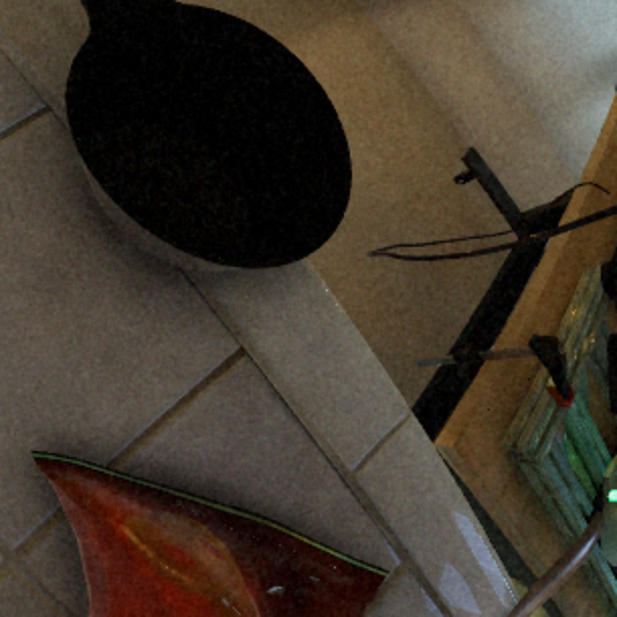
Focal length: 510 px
* **depth at the point at [304, 482] (m):** 0.175
* **larger camera distance the point at [464, 320] or the point at [191, 446]:** point at [464, 320]
* **depth at the point at [346, 3] (m):** 1.569
* **camera distance difference the point at [237, 555] vs the point at [158, 559] (m):** 0.033
* **the point at [69, 531] depth value (m):** 0.133
* **the point at [191, 446] → the point at [69, 531] length (m):** 0.048
